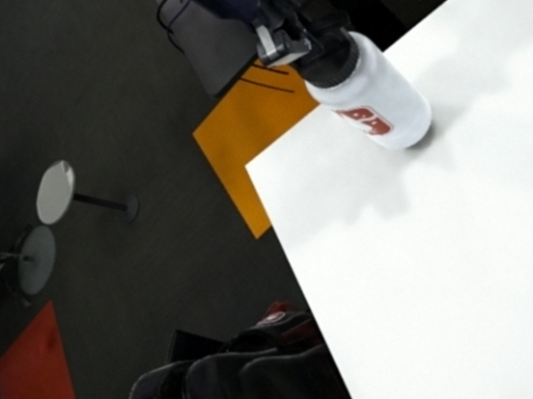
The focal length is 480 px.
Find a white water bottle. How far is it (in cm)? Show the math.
Pixel: (357, 102)
Opposite edges: (350, 124), (398, 69)
Apparent span = √((398 − 350)² + (124 − 69)²) = 73 px
True span ≈ 8.7 cm
Distance from the camera = focal length × true span ÷ apparent span = 480 × 8.7 ÷ 73 = 57.2 cm
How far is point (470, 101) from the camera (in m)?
0.680
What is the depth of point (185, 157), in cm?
211.7
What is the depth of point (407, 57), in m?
0.760
